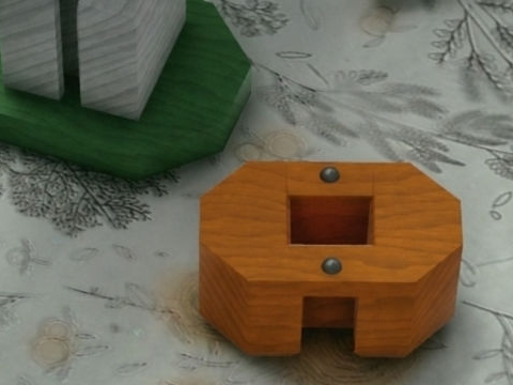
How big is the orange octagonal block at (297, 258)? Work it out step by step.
Physical size ≈ 7.6 cm
Edge pixels: (199, 257), (461, 260)
Size in pixels = √((461 − 199)² + (260 − 257)²) = 262 px
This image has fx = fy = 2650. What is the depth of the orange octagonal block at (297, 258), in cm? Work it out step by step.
Depth = focal length × physical size ÷ size in pixels = 2650 × 7.6 ÷ 262 = 76.9 cm
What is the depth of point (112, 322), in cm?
79.5
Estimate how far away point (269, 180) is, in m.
0.777
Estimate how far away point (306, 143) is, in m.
0.838
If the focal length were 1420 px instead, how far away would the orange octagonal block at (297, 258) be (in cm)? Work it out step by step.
Depth = focal length × physical size ÷ size in pixels = 1420 × 7.6 ÷ 262 = 41.2 cm
